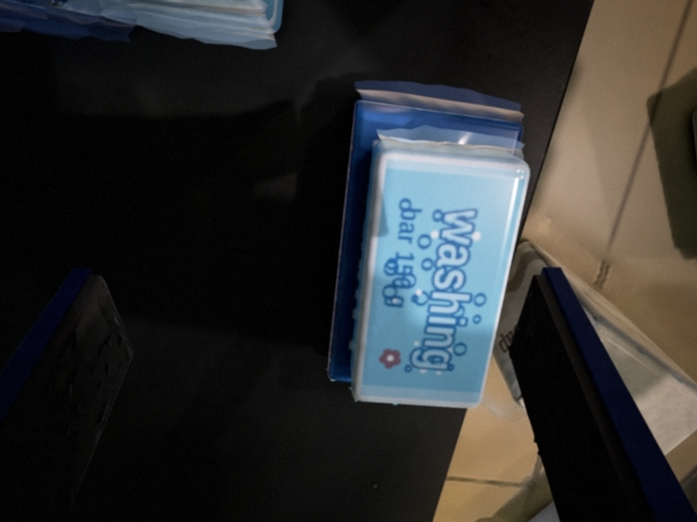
camera range gap the spot at pixel (388, 198) over the spot at pixel (557, 316) ... 7.1 centimetres
depth reading for the spot at pixel (368, 225) ... 17.3 centimetres
the light blue pack located at (445, 258) depth estimate ... 17.3 centimetres
camera-to-spot at pixel (452, 126) distance ... 18.3 centimetres
the spot at pixel (351, 152) distance from viewpoint ... 18.7 centimetres
the spot at pixel (495, 281) z distance from camera ... 17.6 centimetres
the spot at pixel (495, 281) ↔ the spot at pixel (419, 343) distance ... 3.5 centimetres
depth reading for the spot at pixel (419, 343) ... 18.5 centimetres
